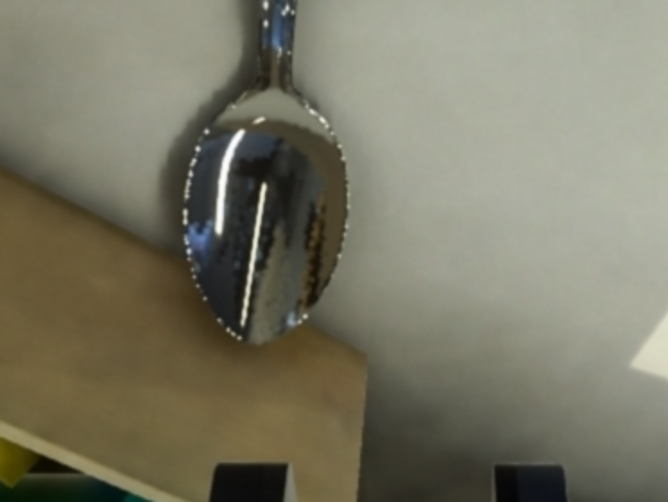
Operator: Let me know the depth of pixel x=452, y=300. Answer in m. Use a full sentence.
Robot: The range from the camera to pixel x=452, y=300 is 0.28 metres.
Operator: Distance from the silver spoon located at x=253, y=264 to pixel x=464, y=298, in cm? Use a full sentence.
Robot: The actual distance between pixel x=464, y=298 and the silver spoon located at x=253, y=264 is close to 5 centimetres.
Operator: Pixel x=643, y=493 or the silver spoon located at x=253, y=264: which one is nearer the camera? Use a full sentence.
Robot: Between pixel x=643, y=493 and the silver spoon located at x=253, y=264, the one more in the foreground is the silver spoon located at x=253, y=264.
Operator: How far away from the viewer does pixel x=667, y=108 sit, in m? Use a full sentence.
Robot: Measured from the camera, pixel x=667, y=108 is 0.24 metres away.
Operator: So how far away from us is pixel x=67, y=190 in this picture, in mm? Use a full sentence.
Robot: In camera coordinates, pixel x=67, y=190 has a depth of 266 millimetres.
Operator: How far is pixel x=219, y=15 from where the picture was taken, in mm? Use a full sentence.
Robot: From where the picture was taken, pixel x=219, y=15 is about 234 millimetres away.
